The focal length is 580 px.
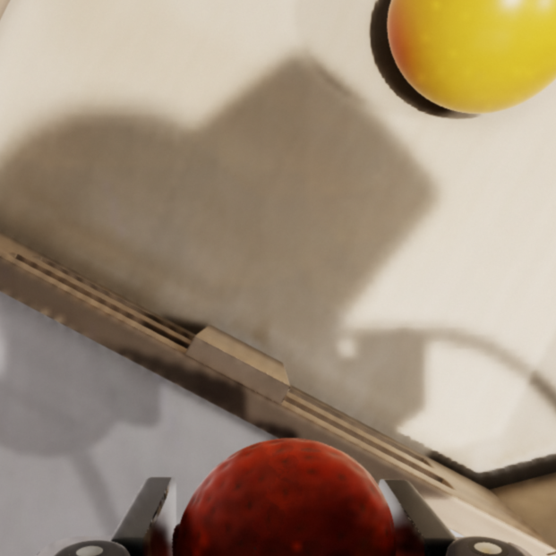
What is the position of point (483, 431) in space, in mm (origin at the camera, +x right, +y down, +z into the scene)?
(73, 55, 206)

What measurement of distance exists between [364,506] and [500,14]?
0.133 m

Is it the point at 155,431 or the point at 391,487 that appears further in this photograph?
the point at 155,431

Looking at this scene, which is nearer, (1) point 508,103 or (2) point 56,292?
(2) point 56,292

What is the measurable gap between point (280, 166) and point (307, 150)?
0.036 ft

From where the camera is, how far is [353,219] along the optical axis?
8.12 inches

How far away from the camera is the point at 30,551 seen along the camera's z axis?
0.676 ft

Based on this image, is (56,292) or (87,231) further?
(87,231)

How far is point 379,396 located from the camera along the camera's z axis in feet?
0.674

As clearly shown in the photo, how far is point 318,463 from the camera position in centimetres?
10.3

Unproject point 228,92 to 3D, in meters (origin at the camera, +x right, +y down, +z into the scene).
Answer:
(-0.017, -0.065, 0.206)

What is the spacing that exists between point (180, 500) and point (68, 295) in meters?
0.096

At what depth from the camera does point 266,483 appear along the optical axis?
0.101m

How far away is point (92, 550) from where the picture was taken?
0.281 ft

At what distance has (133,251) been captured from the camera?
0.668ft

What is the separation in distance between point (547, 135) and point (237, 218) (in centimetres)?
11.3

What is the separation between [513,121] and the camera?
0.209 meters
